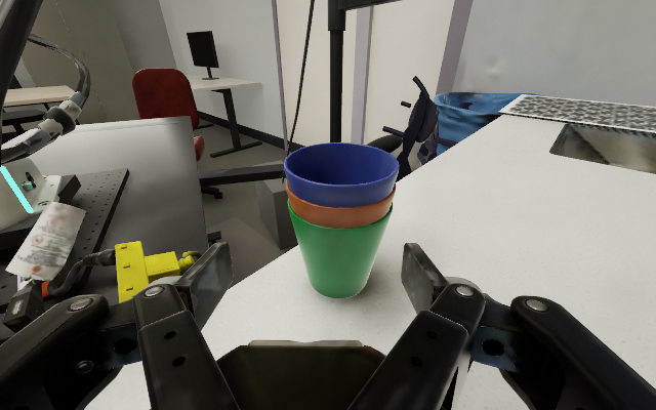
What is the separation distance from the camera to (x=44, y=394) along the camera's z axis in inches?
2.42

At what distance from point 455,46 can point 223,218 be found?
1.848 m

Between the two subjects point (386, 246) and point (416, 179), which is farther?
point (416, 179)

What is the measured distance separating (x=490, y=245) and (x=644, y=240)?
172mm

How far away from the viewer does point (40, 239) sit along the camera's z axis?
0.308 m

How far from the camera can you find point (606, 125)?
0.664 metres

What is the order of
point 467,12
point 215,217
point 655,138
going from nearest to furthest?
point 655,138
point 467,12
point 215,217

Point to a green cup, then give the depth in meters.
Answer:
[338,256], 0.175 meters

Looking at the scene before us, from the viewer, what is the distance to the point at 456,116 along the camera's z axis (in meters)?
1.065

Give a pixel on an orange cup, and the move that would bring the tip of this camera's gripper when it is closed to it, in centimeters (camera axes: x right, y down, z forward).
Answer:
(335,217), offset (1.1, -1.6, 1.3)

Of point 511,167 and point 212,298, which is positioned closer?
point 212,298

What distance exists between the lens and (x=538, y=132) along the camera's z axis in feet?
2.069

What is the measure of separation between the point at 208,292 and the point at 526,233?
32.9cm

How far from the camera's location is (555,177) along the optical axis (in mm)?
412

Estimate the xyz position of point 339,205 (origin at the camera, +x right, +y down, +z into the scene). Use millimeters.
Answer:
(7, 0, 151)

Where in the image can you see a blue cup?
(323,165)

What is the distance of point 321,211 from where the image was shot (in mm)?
154

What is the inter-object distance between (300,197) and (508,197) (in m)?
0.335

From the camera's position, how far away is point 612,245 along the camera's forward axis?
271mm

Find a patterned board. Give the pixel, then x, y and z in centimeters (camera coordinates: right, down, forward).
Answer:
(629, 121), at (80.2, -22.2, 68.1)

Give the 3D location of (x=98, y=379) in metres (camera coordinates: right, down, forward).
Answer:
(-0.069, 0.053, 0.078)
